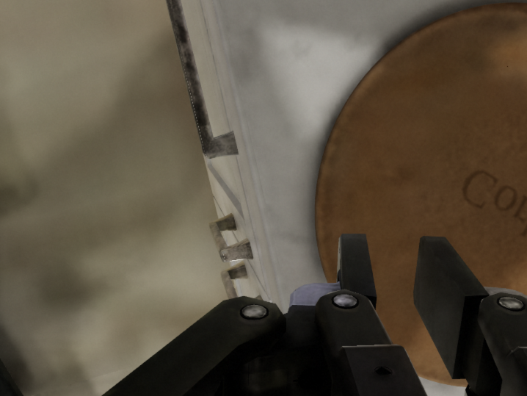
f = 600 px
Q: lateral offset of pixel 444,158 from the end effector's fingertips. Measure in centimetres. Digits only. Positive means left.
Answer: -4.5
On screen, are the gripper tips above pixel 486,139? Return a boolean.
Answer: false
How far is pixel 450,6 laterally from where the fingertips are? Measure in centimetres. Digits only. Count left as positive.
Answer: -4.7
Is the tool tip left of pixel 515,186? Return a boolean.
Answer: true
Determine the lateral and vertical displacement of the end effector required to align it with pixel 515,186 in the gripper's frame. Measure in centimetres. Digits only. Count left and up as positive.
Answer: -8.1, -1.6
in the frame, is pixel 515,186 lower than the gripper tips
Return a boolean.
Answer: false
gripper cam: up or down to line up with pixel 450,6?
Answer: up
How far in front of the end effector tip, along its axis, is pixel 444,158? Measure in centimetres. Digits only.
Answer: 11.0
